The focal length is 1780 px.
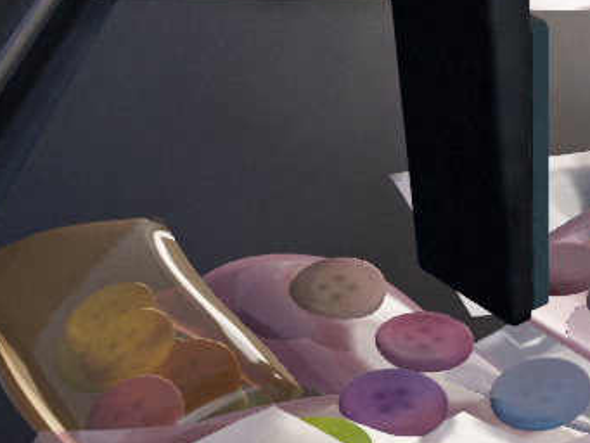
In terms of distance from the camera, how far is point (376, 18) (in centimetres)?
40.7

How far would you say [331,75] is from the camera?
382 millimetres

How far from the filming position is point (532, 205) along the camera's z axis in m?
0.237

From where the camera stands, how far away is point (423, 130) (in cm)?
24.4

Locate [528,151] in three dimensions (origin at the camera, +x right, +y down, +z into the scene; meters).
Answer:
(0.031, -0.009, 0.232)

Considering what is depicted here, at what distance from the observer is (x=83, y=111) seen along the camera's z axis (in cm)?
37.2

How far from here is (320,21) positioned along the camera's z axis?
0.407m

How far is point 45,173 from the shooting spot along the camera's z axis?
0.349 meters

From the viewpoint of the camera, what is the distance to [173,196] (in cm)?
34.0

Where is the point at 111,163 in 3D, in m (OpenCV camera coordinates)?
(-0.035, -0.011, 0.352)

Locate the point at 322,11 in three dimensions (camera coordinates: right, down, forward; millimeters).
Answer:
(6, -48, 412)

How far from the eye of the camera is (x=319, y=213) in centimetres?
33.2
